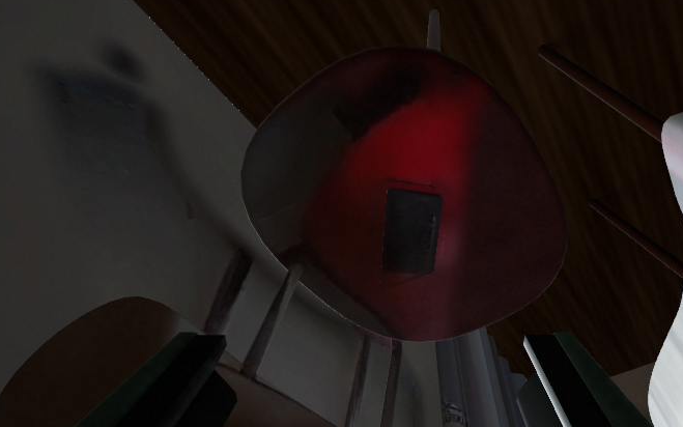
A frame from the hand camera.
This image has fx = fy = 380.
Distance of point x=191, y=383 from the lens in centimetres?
Close to 9cm.

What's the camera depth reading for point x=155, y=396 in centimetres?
I'd say 8cm.

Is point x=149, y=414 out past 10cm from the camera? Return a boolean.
false

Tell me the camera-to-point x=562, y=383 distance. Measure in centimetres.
It's 7cm away.

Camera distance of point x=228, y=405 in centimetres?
Point x=228, y=405 sits about 10cm away.

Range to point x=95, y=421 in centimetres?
Point x=95, y=421 sits about 8cm away.

